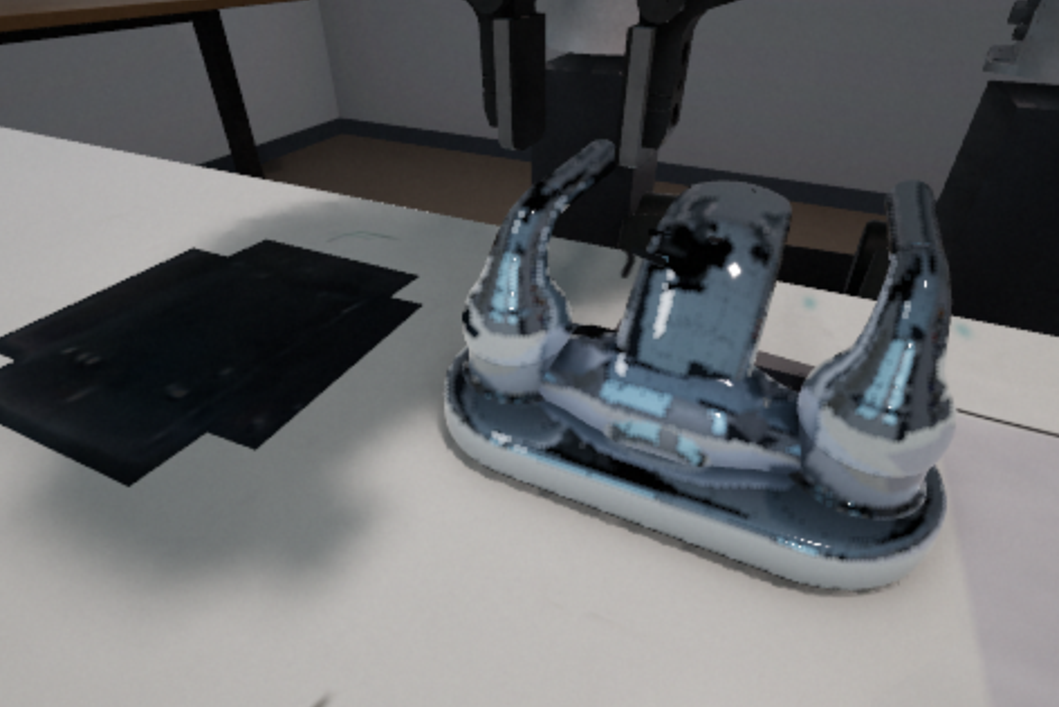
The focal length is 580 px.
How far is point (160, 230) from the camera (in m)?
0.306
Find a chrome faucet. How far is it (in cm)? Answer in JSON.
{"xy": [674, 445], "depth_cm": 15.1}
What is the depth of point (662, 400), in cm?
15.1
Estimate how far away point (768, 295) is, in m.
0.156
